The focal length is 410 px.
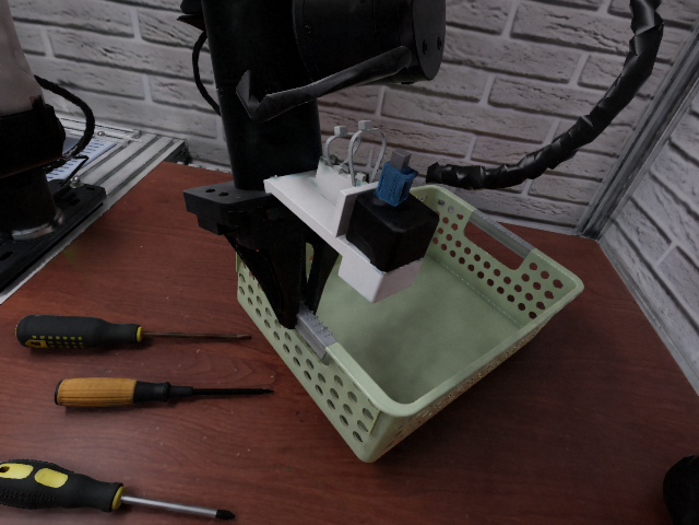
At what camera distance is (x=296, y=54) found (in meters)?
0.220

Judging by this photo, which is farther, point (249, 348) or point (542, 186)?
point (542, 186)

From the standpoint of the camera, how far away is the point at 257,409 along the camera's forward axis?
346mm

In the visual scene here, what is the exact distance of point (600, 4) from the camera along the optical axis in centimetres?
54.2

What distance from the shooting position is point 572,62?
0.585 meters

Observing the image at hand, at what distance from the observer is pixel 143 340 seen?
0.383m

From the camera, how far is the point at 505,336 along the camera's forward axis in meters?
0.448

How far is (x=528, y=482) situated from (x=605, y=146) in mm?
554

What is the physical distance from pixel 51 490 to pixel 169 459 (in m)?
0.071

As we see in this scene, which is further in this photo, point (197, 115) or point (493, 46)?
point (197, 115)

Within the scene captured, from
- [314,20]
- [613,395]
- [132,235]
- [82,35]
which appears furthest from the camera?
[82,35]

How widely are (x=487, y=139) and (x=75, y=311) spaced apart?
0.609m

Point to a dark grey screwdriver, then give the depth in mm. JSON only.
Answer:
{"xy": [83, 331], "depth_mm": 351}

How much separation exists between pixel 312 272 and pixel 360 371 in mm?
71

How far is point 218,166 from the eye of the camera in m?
0.746

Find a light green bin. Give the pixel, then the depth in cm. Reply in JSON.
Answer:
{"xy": [471, 331], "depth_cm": 43.9}

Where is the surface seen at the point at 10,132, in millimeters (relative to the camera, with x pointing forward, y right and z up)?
(364, -301, 115)

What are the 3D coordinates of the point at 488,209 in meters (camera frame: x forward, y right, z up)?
(0.746, 0.253, 0.096)

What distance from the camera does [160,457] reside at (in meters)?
0.305

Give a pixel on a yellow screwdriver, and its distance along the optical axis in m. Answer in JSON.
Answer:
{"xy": [119, 387], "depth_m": 0.321}
